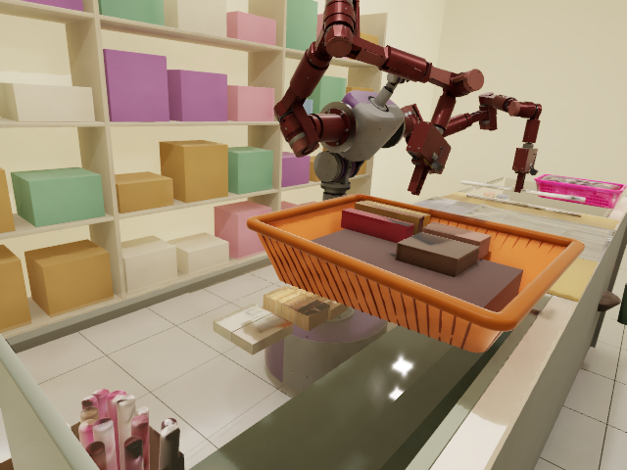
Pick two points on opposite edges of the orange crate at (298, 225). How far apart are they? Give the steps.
Physical size ~ 49.7 cm
Edges: (259, 239), (540, 298)
Apparent size = sqrt((540 - 259)**2 + (298 - 239)**2) = 287 px
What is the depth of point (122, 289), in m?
2.319
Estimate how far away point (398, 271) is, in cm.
78.1
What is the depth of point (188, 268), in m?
2.670
